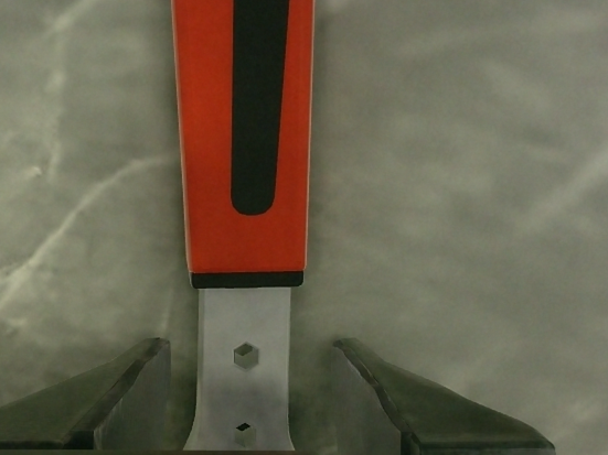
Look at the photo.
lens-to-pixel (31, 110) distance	18.1 cm
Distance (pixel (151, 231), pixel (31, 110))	4.4 cm
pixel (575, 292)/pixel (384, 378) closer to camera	pixel (384, 378)
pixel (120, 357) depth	16.0 cm
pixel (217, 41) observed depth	16.4 cm
